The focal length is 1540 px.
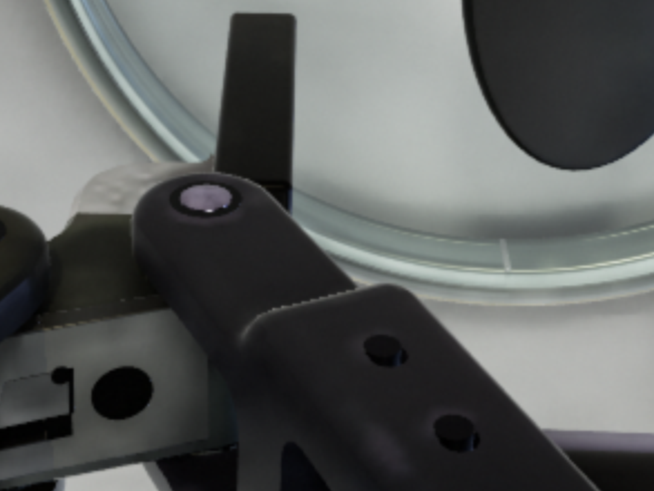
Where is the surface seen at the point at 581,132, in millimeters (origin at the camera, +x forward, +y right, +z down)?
(209, 34, -15)

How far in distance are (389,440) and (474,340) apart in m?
0.211

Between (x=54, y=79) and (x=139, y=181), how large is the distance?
13.8cm

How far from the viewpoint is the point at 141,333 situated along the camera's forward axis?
0.120 meters

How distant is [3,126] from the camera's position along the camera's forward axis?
0.273 meters

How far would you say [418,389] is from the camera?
0.309 feet

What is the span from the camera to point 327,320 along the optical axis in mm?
100

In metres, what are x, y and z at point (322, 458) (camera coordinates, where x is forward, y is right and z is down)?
(0.094, 0.000, 0.013)

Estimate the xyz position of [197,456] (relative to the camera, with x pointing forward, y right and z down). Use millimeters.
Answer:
(130, -11, 18)

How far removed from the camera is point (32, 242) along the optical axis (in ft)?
0.381

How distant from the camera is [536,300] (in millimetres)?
277

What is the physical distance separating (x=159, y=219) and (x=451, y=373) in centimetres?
3.3

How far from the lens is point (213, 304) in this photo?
0.360 ft

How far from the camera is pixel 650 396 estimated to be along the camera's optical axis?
1.006ft

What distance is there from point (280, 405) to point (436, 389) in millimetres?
11

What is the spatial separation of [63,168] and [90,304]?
16.2 centimetres

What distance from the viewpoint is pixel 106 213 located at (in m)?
0.132
